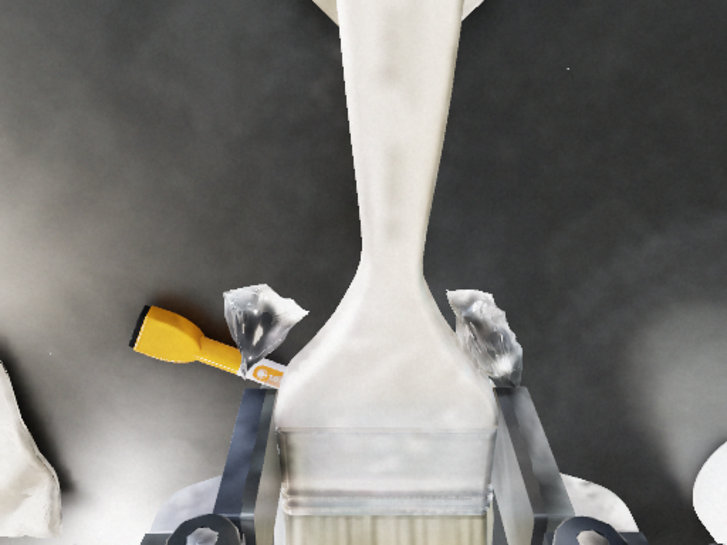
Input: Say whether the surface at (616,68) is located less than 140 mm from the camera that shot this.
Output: Nope
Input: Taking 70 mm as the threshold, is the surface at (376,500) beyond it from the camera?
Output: Yep
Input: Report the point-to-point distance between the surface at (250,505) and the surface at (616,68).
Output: roughly 185 mm
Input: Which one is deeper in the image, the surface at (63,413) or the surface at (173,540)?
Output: The farther one is the surface at (63,413).
